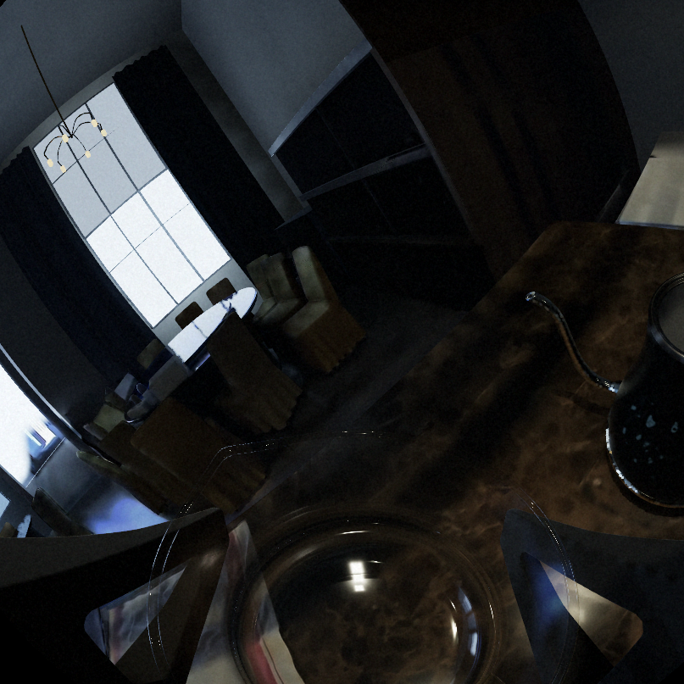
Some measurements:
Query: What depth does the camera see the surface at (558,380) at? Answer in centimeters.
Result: Maybe 33.6 cm.
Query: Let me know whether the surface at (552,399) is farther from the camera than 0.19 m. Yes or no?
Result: yes
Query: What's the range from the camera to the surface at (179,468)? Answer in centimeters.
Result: The camera is 168.3 cm from the surface at (179,468).
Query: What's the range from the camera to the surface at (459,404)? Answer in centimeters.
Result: About 41.1 cm from the camera.
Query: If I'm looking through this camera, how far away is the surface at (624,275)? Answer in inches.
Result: It's about 14.1 in away.
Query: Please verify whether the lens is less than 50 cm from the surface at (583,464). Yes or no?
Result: yes
